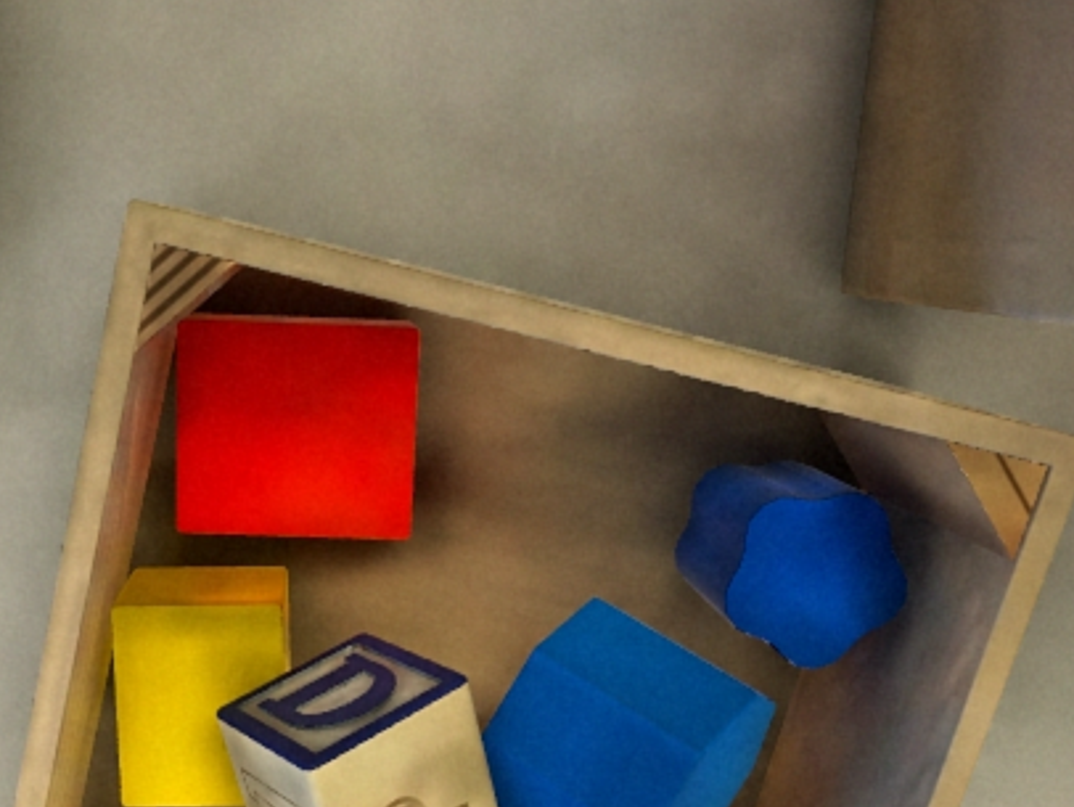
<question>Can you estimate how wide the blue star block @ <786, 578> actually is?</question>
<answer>2.8 cm</answer>
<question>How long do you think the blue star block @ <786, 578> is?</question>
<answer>4.1 cm</answer>
